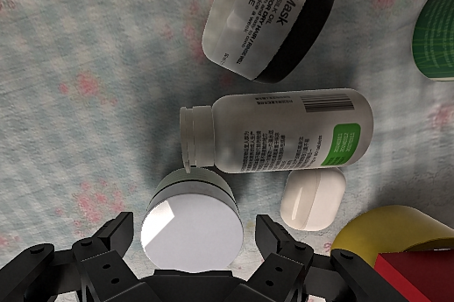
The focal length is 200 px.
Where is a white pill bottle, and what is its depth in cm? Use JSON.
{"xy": [311, 128], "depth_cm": 10.5}
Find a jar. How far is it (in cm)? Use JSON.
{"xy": [209, 179], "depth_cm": 14.0}
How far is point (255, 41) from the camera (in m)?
0.089
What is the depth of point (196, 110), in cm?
11.6
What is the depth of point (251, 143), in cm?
10.6
